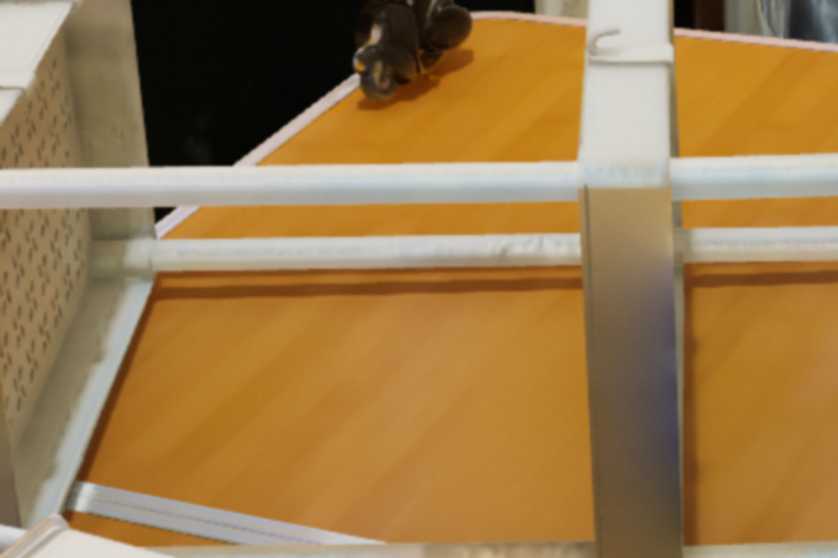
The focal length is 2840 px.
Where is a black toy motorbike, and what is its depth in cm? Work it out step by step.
Position in the image: (381, 27)
Endpoints: (357, 20), (444, 55)
Apparent size = sqrt((444 - 357)^2 + (55 - 20)^2) = 94 px
Physical size ≈ 5.8 cm
Depth = focal length * physical size / apparent size = 2840 * 5.8 / 94 = 175.2 cm
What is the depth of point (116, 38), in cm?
138.4
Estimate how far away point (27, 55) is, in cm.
118.8
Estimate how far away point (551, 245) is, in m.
1.409
